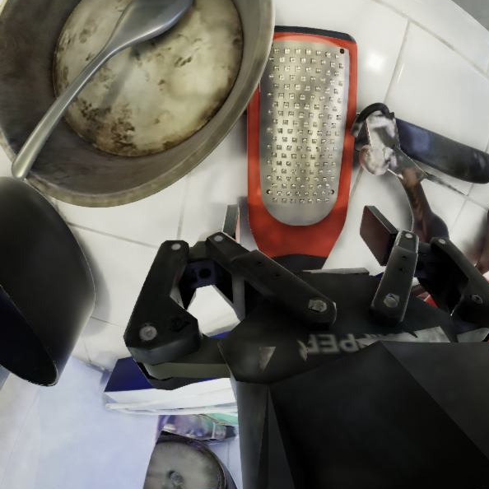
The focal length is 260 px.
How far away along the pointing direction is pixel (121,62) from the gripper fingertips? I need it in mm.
11
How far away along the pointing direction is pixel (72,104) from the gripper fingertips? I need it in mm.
11
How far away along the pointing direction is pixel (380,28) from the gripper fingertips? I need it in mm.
14
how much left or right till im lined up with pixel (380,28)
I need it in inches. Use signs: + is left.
-2.1
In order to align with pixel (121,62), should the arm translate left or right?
left
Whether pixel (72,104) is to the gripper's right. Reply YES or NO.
NO.
